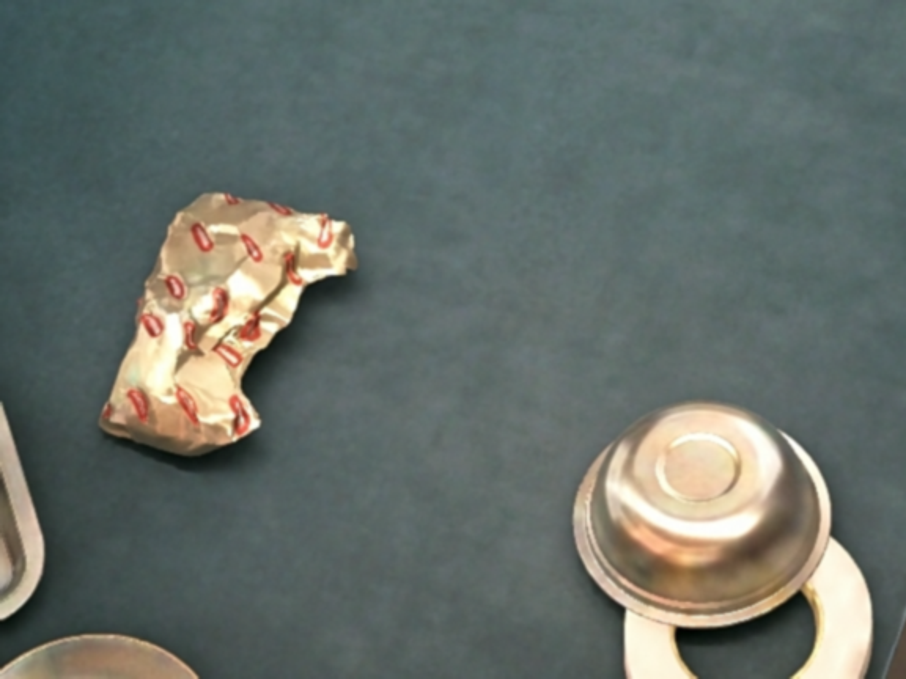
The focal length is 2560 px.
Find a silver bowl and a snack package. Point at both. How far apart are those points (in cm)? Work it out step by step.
Silver bowl: pixel (719, 533), depth ≈ 125.1 cm
Snack package: pixel (184, 329), depth ≈ 132.6 cm
Offset across the image ≈ 29.1 cm
Depth offset = 132.6 − 125.1 = 7.5 cm
Straight-line distance = √(offset across the image² + depth offset²) = √(29.1² + 7.5²) = 30.1 cm
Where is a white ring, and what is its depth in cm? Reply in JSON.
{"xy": [828, 594], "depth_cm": 127.9}
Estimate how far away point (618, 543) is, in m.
1.269
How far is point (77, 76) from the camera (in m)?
1.467
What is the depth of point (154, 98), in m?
1.458
